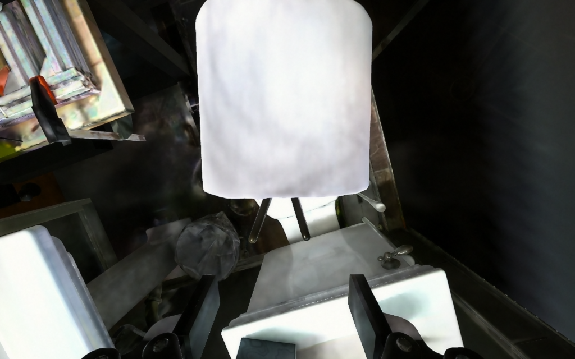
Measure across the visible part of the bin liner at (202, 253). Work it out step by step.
Actual size ≈ 28.7 cm
Edges: (179, 266), (237, 234)
Apparent size = sqrt((237 - 179)^2 + (266 - 234)^2) = 66 px
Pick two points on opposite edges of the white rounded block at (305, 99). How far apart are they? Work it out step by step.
Actual size ≈ 10.7 cm
Edges: (198, 99), (371, 99)
Apparent size = 371 - 198 = 173 px
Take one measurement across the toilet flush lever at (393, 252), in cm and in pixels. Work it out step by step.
Actual size ≈ 8.4 cm
Edges: (377, 258), (412, 247)
Apparent size = sqrt((412 - 377)^2 + (258 - 247)^2) = 37 px
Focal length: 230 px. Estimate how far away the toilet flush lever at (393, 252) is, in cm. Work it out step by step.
Distance from the camera = focal length * actual size / apparent size = 230 * 8.4 / 37 = 52.2 cm
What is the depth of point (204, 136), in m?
0.143
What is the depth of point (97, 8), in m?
0.512
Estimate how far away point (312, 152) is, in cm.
12.3
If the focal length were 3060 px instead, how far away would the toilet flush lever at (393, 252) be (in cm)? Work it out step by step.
Distance from the camera = focal length * actual size / apparent size = 3060 * 8.4 / 37 = 694.7 cm
